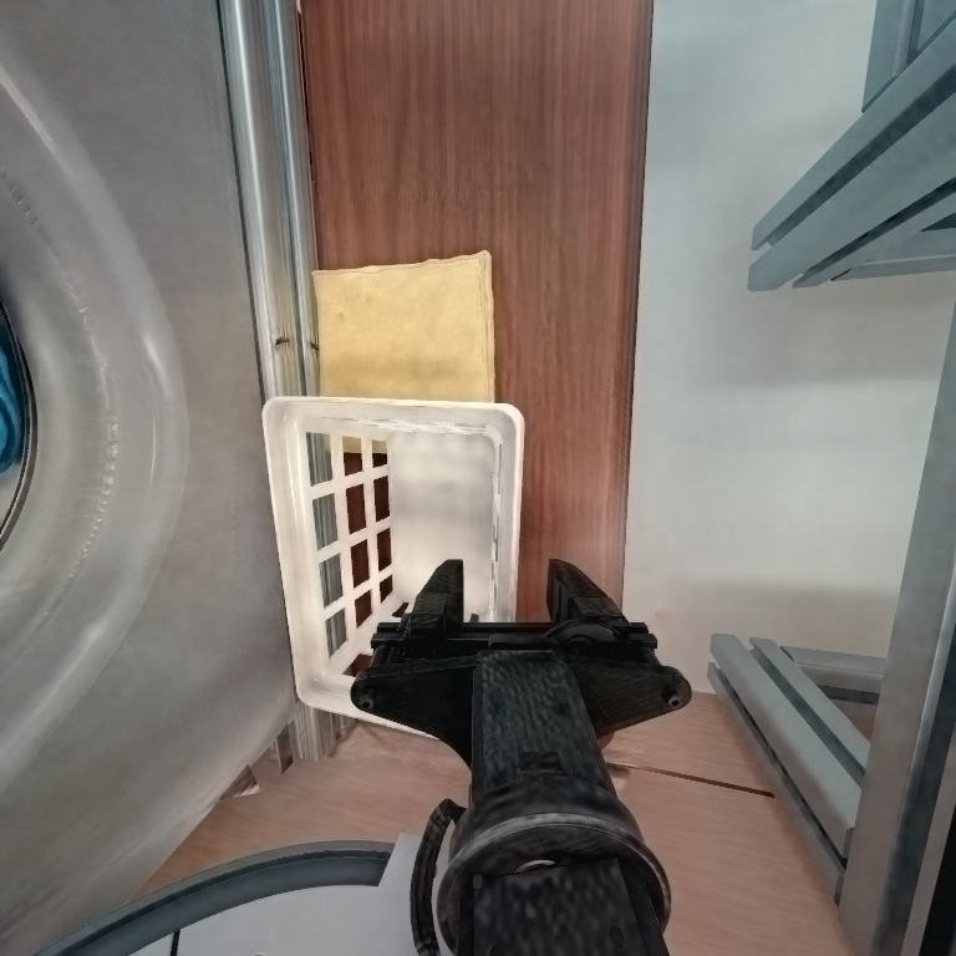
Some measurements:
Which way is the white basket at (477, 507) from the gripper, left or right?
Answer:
Left.
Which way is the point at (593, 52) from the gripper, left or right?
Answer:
Right.
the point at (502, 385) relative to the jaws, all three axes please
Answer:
Left 0.0 cm, then up 9.5 cm, then forward 3.6 cm.
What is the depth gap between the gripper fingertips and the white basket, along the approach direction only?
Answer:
Around 2.9 cm.
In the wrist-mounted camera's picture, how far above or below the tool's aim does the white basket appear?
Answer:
Up 3.0 cm.
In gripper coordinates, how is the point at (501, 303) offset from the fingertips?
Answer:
Left 0.1 cm, then up 13.7 cm, then forward 3.8 cm.
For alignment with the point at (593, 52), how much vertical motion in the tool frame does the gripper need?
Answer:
Up 23.8 cm.
